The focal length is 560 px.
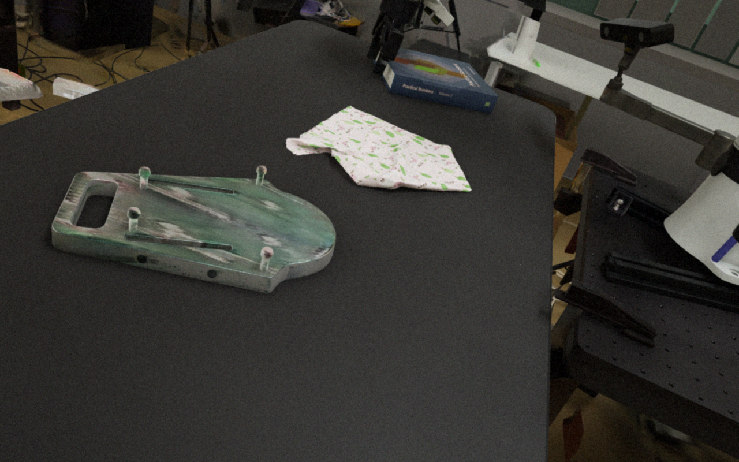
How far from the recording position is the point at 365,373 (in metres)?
0.504

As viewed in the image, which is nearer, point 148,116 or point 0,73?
point 148,116

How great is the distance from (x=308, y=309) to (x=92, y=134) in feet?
1.273

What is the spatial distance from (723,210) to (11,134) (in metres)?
0.882

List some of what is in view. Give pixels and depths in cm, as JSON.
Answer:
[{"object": "flat board", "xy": [208, 243], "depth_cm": 56.4}, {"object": "blue book", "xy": [463, 93], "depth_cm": 118.2}, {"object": "white cloth", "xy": [354, 134], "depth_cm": 93.4}]

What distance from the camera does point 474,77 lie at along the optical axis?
4.180 feet

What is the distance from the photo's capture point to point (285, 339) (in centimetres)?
51.2

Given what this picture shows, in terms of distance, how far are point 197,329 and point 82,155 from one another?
0.314 m

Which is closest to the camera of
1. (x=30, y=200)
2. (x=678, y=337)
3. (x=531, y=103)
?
(x=30, y=200)

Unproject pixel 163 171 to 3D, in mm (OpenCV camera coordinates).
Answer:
(-253, -73, 687)

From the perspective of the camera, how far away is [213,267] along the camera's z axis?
538 mm

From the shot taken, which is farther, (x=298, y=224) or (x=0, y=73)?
(x=0, y=73)

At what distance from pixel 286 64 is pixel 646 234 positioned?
73.7 centimetres

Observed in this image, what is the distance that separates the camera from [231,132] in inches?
32.34

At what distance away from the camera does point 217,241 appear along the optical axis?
22.43 inches

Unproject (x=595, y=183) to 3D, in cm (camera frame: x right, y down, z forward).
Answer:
(39.9, -8.3, 99.0)

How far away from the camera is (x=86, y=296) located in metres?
0.490

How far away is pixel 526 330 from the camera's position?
621 mm
